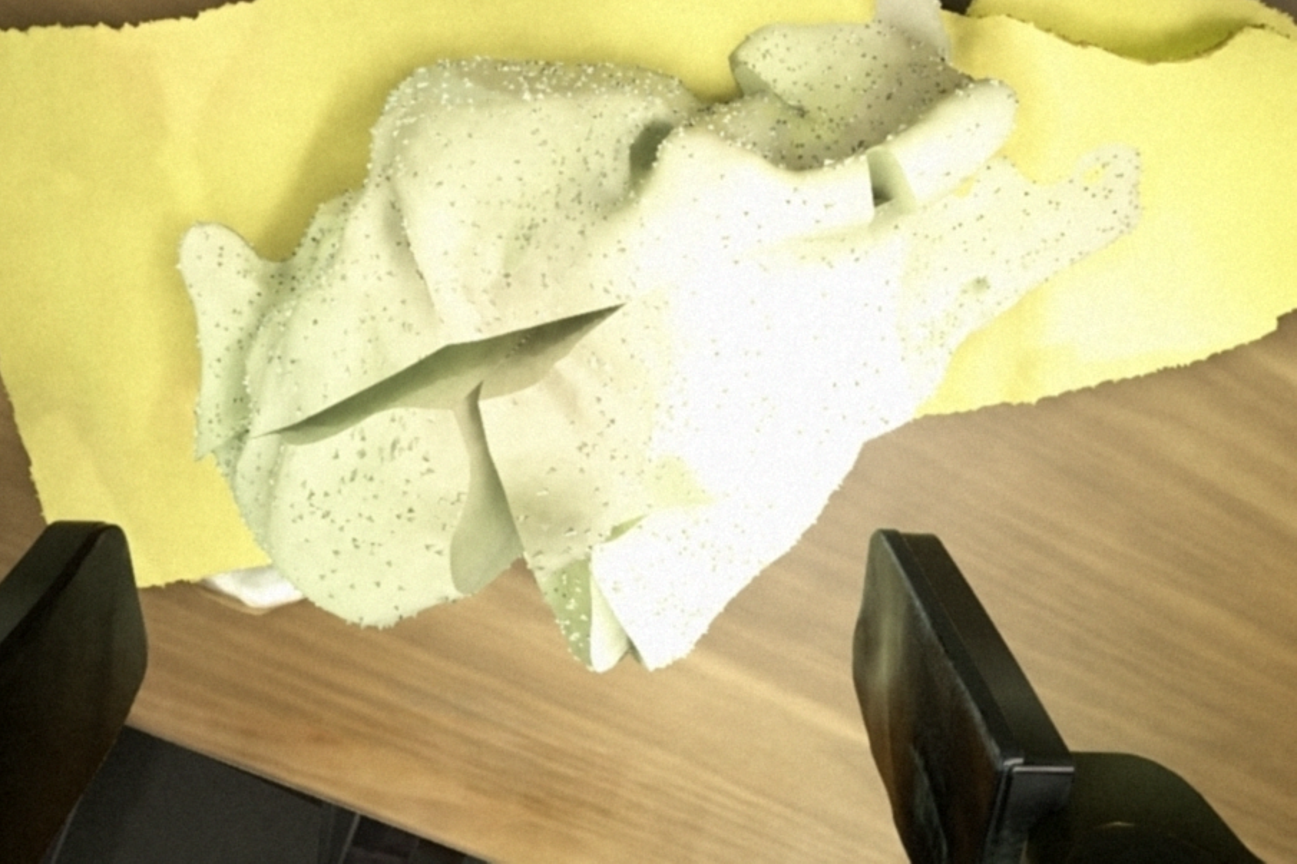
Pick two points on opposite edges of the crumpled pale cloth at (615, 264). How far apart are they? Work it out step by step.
Actual size ≈ 13.2 cm
Edges: (428, 66), (832, 492)
Size in the image = √((832 − 428)² + (492 − 66)²) = 587 px
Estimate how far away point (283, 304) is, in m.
0.22
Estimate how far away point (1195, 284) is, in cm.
26.6
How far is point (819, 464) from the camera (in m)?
0.22
